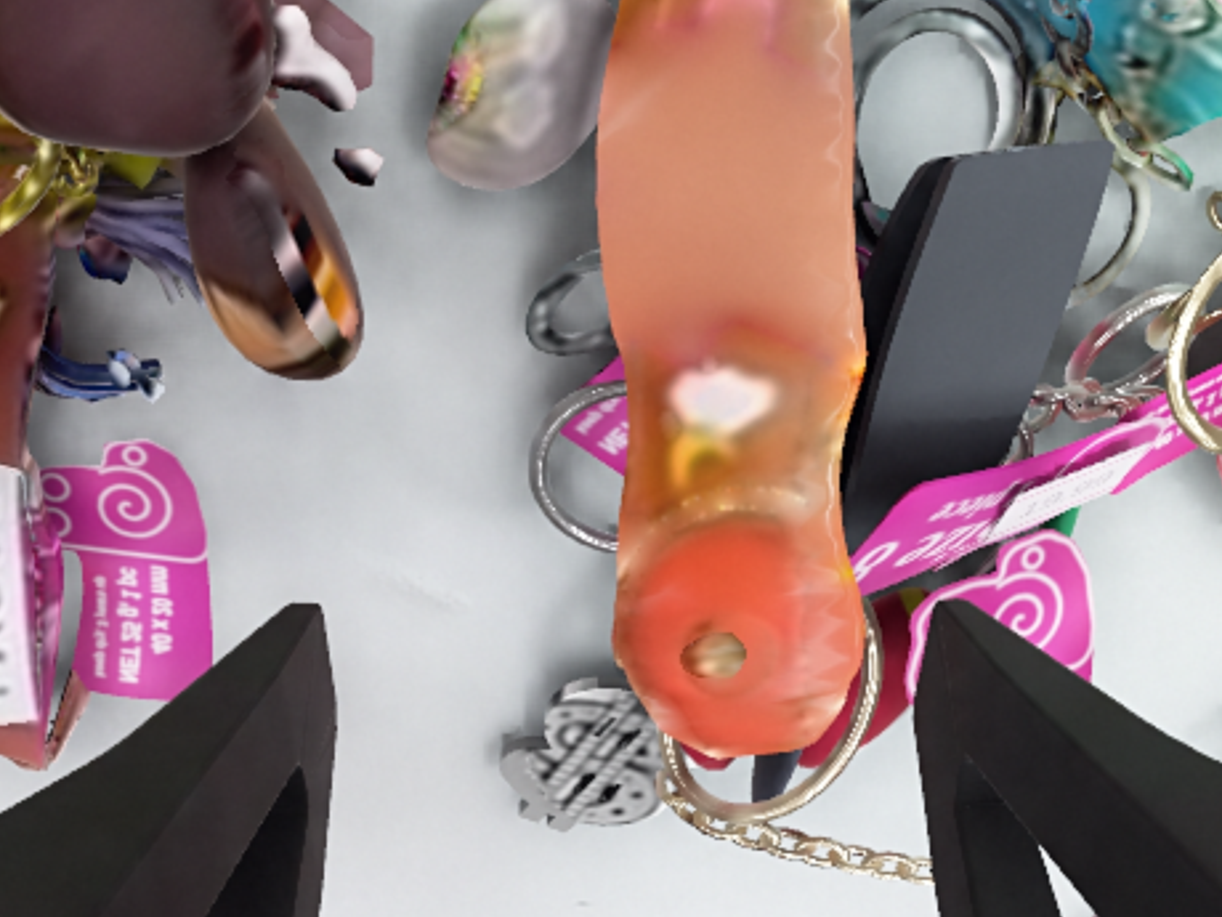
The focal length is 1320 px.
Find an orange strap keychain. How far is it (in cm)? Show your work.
Position in the image: (697, 602)
Opposite edges: (619, 352), (862, 331)
Span in pixels = sqrt((862 - 619)^2 + (352 - 331)^2) = 244 px
Physical span: about 2.5 cm
Distance = focal length * physical span / span in pixels = 1320 * 2.5 / 244 = 13.5 cm
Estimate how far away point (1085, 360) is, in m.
0.16
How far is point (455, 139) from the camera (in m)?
0.15
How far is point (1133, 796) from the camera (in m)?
0.07
